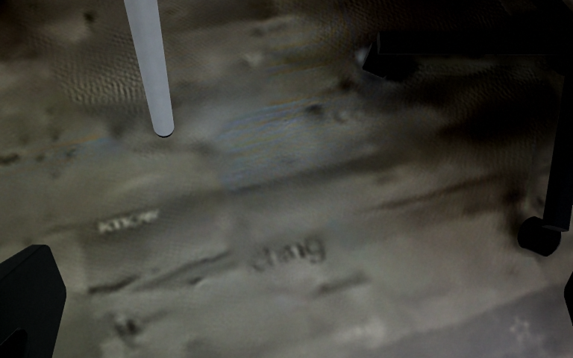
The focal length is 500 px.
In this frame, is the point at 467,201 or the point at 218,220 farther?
the point at 467,201

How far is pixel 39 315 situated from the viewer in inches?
3.47

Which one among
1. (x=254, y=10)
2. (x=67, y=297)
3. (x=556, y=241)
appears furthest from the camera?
(x=254, y=10)

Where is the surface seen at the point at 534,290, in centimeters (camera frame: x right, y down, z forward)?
(40.4, 18.1, 81.0)

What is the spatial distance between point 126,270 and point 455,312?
1.653 ft

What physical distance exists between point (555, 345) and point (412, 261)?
0.848 feet

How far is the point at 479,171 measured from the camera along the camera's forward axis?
0.867 metres

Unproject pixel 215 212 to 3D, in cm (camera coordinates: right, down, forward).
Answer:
(-10.9, 5.1, 76.9)

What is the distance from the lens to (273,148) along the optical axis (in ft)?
2.687

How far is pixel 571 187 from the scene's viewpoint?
2.539 feet

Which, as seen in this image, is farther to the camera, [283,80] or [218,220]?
[283,80]

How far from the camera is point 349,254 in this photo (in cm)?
78.0

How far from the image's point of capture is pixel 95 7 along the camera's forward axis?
33.57 inches

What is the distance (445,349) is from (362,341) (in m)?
0.130

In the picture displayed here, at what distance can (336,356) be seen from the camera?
726mm

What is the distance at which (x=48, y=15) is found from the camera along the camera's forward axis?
834 millimetres

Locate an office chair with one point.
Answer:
(553, 11)

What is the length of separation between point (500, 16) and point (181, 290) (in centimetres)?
80.1
